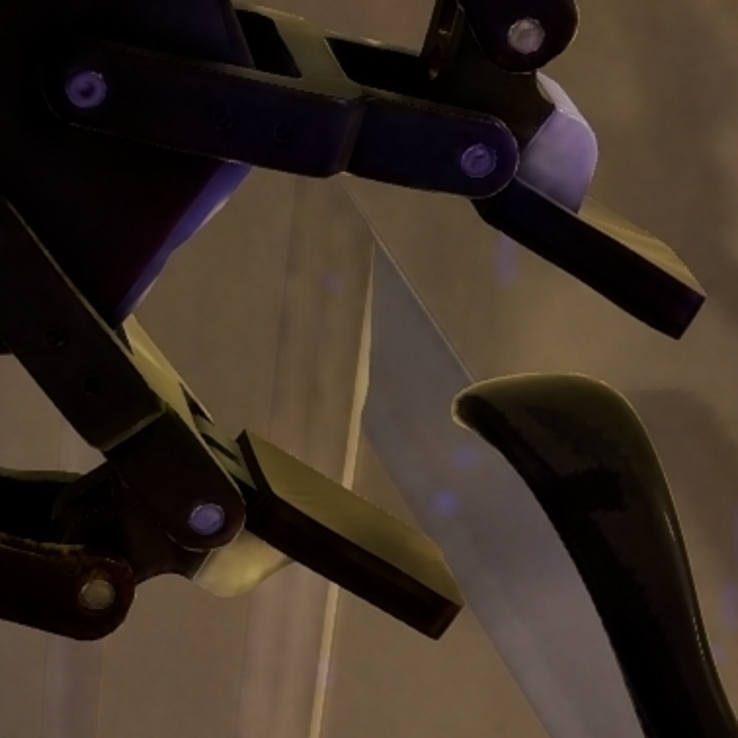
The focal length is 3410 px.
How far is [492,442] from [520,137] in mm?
60

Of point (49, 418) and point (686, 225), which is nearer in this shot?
point (686, 225)

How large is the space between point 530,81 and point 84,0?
65 millimetres

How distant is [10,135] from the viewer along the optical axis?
1.497ft

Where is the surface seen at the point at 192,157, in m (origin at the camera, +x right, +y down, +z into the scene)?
(-0.024, -0.029, 0.463)

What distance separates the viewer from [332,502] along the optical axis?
1.662 feet

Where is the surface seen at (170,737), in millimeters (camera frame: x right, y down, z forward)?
(-53, 98, 906)

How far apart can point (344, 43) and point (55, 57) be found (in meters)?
0.052

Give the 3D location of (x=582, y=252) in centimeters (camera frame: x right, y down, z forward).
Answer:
(3.0, -1.6, 48.4)

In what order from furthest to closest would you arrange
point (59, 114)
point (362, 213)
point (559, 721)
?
1. point (362, 213)
2. point (559, 721)
3. point (59, 114)

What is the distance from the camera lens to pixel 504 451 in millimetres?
515

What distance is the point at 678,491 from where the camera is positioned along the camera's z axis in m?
0.599

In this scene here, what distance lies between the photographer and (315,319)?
2.535 feet

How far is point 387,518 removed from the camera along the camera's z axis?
51.8 centimetres

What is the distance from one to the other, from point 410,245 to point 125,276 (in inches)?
9.20

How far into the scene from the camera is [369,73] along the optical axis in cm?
48.6

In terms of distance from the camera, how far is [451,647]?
709 mm

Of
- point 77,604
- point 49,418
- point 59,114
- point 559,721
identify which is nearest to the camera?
point 59,114

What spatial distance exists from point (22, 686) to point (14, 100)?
61.1 centimetres

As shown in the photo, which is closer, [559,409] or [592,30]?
[559,409]

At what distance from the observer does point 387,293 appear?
742 millimetres

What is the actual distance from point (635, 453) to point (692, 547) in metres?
0.088

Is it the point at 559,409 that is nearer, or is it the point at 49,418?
the point at 559,409
